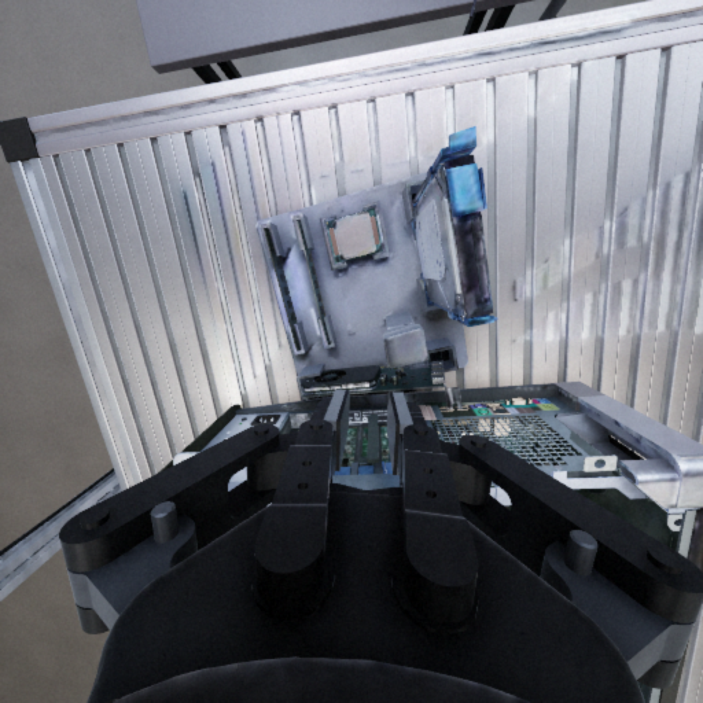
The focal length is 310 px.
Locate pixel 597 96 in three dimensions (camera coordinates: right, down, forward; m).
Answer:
(0.242, -0.250, 0.304)

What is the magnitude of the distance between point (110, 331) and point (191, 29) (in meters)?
0.58

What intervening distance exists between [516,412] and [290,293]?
288 mm

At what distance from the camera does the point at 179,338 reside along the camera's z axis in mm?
397

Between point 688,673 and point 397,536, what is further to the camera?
point 688,673

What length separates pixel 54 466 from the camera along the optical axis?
1274 mm

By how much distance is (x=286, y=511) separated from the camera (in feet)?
0.20

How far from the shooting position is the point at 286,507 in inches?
2.49

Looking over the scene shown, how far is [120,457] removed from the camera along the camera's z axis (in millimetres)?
451

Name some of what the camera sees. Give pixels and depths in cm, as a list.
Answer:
- circuit card (360, 381): 30.9 cm
- ram stick (276, 260): 34.1 cm
- memory module (321, 319): 34.4 cm
- cpu (363, 235): 33.3 cm
- hard drive (462, 231): 19.5 cm

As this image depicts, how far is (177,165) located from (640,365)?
57.9 centimetres

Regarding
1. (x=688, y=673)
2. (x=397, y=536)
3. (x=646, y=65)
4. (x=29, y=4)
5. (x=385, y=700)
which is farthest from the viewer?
(x=29, y=4)

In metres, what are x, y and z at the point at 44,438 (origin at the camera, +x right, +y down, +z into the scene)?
(-1.230, 0.349, 1.244)

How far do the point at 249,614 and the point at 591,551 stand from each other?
0.07 metres

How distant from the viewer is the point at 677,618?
2.24 inches

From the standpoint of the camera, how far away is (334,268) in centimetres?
34.5

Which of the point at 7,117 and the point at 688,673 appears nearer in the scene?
the point at 688,673

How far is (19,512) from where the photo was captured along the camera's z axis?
4.424 feet
